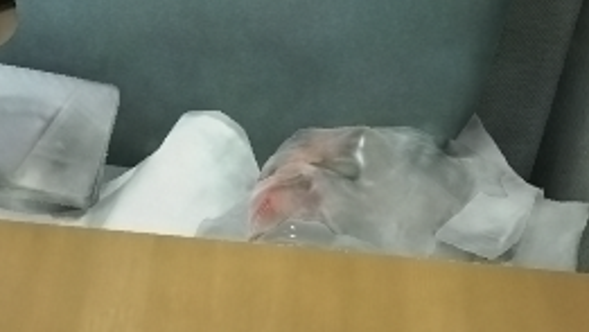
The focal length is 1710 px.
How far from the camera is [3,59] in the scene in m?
1.206

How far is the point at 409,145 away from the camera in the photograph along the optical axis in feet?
3.856

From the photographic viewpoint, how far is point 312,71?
3.975 feet

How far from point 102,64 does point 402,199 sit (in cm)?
24.1

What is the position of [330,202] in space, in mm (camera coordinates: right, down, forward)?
(23, 23, 1104)

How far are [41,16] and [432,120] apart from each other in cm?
29.1

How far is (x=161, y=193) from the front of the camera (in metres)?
1.129

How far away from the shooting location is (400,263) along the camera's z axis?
0.711m

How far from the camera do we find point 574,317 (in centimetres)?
69.3

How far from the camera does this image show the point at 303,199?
109.6cm

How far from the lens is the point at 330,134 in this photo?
3.772 feet

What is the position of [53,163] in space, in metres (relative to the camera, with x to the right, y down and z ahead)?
(-0.163, -0.002, 1.148)

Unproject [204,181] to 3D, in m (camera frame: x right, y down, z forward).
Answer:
(-0.060, 0.010, 1.130)

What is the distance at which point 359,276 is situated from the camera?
0.700 m
